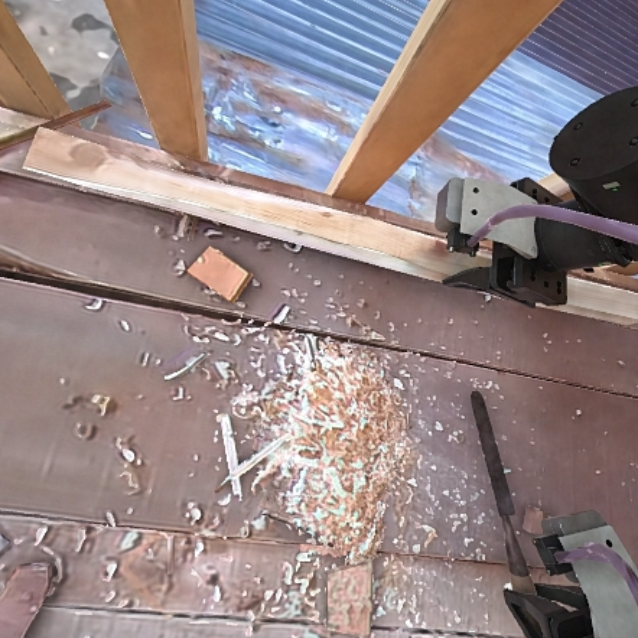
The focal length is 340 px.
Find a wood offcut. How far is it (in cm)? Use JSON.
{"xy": [357, 609], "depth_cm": 31.9}
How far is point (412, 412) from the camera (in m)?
0.374
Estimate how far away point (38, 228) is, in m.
0.338
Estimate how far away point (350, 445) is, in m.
0.340
